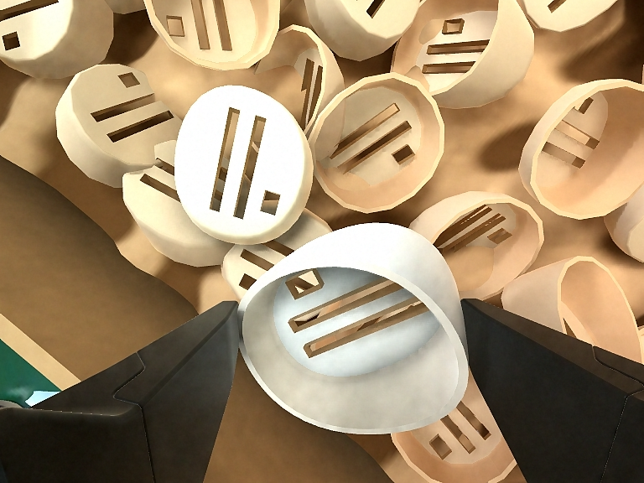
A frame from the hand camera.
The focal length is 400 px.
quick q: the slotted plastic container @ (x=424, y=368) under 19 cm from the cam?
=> Yes.
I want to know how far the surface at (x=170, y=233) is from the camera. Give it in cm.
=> 16.7 cm.
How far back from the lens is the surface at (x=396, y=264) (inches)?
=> 3.3 in.
